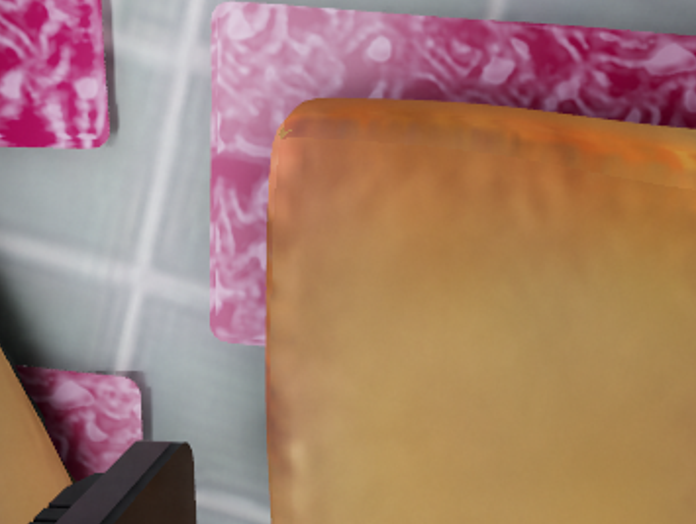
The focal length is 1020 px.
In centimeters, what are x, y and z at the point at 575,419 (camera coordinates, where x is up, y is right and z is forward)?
(-2.3, 3.3, 14.6)

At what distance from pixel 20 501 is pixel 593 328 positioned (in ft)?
0.313

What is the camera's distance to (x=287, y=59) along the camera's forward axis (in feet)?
0.554

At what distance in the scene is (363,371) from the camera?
0.150 meters

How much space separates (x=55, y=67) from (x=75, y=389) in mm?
56

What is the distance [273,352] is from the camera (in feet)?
0.501

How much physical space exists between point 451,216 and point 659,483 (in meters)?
0.049

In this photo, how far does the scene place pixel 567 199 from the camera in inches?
5.61

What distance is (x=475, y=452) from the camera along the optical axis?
149 millimetres

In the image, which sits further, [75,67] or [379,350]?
[75,67]

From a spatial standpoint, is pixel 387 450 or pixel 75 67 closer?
pixel 387 450

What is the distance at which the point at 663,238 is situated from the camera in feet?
0.459

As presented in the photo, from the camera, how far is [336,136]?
149 mm

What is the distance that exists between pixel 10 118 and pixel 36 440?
0.054 m

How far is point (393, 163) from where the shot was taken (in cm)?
14.7

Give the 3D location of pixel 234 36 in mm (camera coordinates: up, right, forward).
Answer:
(36, -18, 169)

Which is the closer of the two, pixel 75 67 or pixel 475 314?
pixel 475 314
